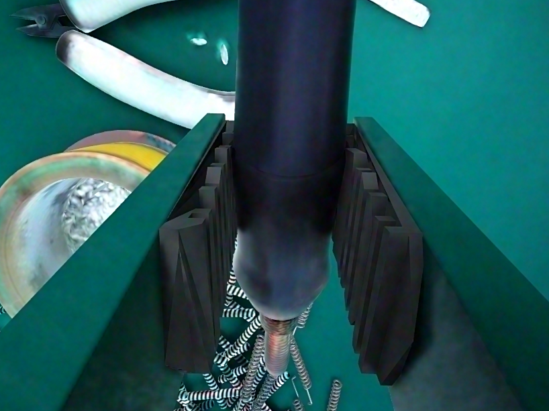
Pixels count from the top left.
For the fingertips to be even with the white bar near (409, 11), the arm must advance 4.5 inches.
Seen from the camera, the silver metal coil near (268, 381) lies at a depth of 7.8 inches.
The white bar near (409, 11) is positioned to the gripper's right.
With respect to the gripper tips, the lateral displacement of the silver metal coil near (268, 381) is 0.3 inches to the left.
To line the gripper up with the white bar near (409, 11) in its own frame, it must move 1.2 inches up.
